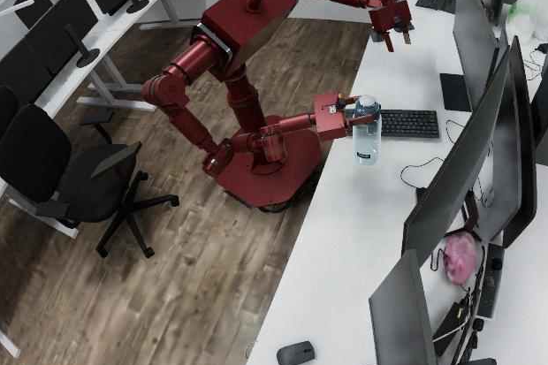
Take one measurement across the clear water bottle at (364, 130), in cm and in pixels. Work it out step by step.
True size ≈ 8.2 cm
Opposite edges: (352, 130), (380, 130)
Size in pixels = 380 - 352 = 28 px
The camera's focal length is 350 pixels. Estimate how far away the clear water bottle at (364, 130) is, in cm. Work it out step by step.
Distance from the camera = focal length × true size / size in pixels = 350 × 8.2 / 28 = 102.5 cm
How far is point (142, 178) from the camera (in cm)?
238.0
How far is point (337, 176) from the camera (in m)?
1.186
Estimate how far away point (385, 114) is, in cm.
125.4
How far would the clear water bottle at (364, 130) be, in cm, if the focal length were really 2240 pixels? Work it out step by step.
Distance from the camera = focal length × true size / size in pixels = 2240 × 8.2 / 28 = 656.0 cm
